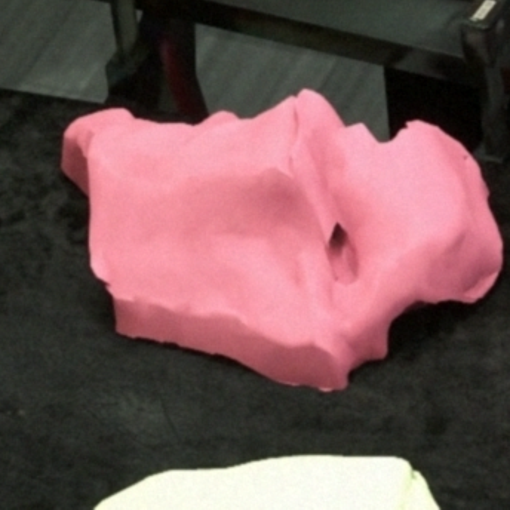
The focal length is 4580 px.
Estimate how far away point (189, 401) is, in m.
2.253
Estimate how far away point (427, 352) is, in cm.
226.4
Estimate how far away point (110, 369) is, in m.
2.275
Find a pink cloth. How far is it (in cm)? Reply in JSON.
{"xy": [236, 252], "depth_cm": 226.1}
